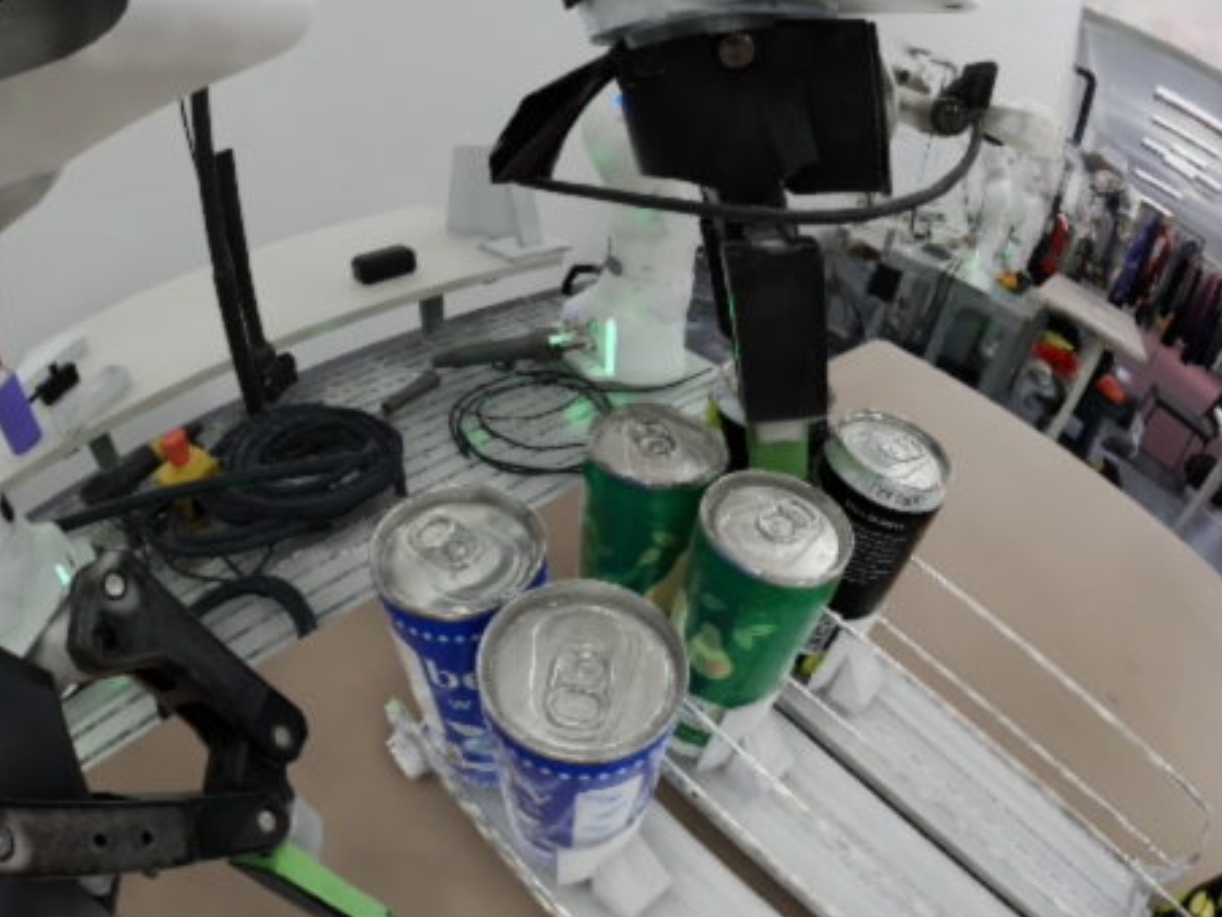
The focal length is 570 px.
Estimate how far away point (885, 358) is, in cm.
62.7
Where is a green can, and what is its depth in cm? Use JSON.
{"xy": [761, 591], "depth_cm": 16.3}
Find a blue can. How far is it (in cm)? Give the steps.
Pixel: (604, 672)
Edges: (489, 740), (686, 691)
Span in the image = sqrt((686 - 489)^2 + (740 - 691)^2) = 203 px
Actual span ≈ 4.9 cm
Distance = focal length * actual span / span in the image = 570 * 4.9 / 203 = 13.8 cm
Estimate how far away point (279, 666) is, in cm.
26.7
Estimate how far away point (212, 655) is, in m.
0.088
